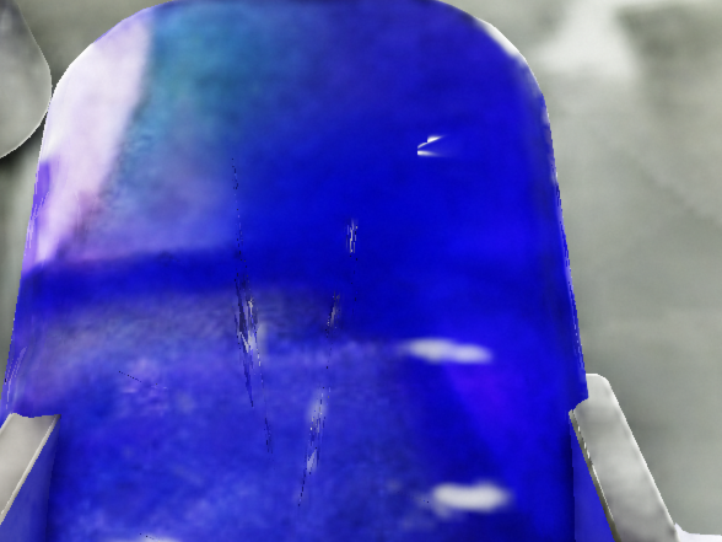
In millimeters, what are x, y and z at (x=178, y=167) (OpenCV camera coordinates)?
(-23, -13, 116)

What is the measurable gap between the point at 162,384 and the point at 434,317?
32 mm

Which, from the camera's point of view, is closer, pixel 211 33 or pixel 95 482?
pixel 95 482

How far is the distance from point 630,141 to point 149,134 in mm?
97

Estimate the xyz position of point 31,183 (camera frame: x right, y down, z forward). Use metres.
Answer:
(-0.062, -0.016, 0.171)

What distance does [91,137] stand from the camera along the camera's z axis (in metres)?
0.12

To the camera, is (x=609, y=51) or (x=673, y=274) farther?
(x=609, y=51)

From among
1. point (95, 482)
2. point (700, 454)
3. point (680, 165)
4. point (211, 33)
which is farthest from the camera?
point (680, 165)

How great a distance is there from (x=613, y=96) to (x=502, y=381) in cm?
9.4

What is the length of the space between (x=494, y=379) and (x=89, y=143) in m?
0.06

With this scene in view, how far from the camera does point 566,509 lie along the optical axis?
3.85 inches

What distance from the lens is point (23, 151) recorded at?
17.4 centimetres

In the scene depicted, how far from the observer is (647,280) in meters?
0.16

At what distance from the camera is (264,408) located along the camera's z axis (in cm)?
10.2

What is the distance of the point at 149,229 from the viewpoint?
0.11 m

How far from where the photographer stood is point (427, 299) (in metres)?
0.11

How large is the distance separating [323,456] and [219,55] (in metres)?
0.06

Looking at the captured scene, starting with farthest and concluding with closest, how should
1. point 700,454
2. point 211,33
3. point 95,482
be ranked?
point 700,454, point 211,33, point 95,482

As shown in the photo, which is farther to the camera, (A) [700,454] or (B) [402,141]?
(A) [700,454]

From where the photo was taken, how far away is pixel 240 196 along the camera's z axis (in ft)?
0.37

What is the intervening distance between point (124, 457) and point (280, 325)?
0.02 metres

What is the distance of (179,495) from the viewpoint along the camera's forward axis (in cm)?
9.8

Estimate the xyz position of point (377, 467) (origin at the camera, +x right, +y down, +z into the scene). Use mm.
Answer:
(2, 22, 99)
